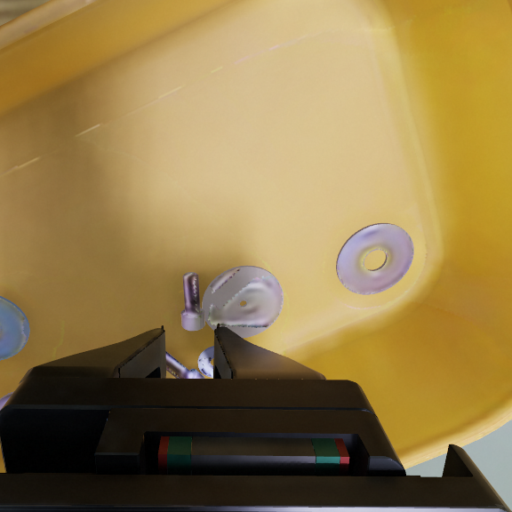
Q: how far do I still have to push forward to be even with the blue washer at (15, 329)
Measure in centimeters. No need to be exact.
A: 1 centimeter
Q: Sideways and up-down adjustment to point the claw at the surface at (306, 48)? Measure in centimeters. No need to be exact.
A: right 4 centimeters and up 10 centimeters
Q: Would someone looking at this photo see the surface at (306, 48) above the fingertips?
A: yes
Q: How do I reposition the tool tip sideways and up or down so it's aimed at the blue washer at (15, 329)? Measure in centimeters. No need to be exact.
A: left 7 centimeters and up 0 centimeters
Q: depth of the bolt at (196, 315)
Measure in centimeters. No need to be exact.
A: 17 centimeters
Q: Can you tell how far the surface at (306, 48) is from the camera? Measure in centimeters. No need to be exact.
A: 14 centimeters
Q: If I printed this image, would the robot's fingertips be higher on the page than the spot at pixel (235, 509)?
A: yes
